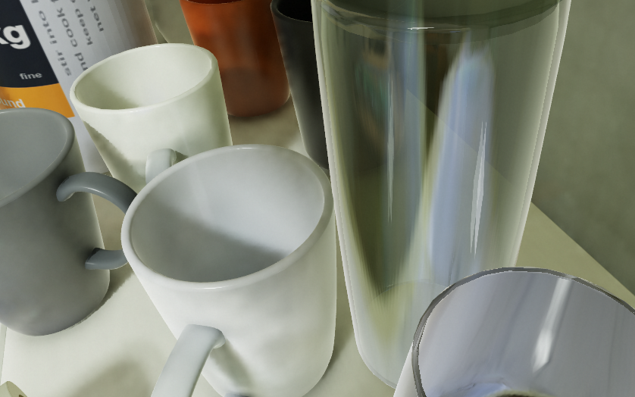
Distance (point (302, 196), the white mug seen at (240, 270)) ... 6.3 cm
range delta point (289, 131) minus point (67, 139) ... 16.7 cm
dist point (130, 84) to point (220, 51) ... 8.9 cm
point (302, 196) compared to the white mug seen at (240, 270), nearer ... point (302, 196)
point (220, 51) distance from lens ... 38.9 cm
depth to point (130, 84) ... 32.2 cm
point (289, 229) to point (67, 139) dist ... 11.2 cm
